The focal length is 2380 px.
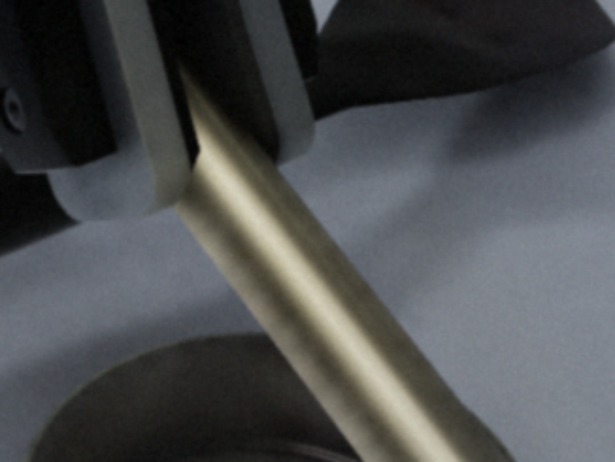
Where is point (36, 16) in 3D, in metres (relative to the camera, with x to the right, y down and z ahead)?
(-0.026, -0.021, 0.230)

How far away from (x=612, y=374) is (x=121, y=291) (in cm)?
10.4

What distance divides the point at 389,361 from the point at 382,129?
0.326 metres

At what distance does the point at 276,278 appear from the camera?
0.752 ft

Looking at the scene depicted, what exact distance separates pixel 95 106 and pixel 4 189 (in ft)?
0.756

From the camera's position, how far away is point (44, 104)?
0.756 ft

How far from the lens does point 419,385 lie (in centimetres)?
22.3

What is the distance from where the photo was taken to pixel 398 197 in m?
0.531

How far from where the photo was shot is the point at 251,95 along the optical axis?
0.239m

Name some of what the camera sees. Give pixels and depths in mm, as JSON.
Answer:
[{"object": "black utensil", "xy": [412, 25], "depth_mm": 550}]

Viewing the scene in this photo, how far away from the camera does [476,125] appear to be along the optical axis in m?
0.554

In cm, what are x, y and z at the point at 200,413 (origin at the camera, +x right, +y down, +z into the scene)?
(-2.0, 3.5, 45.8)

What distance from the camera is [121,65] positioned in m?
0.231

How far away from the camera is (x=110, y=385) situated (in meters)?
0.441

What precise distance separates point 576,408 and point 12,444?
0.380 ft
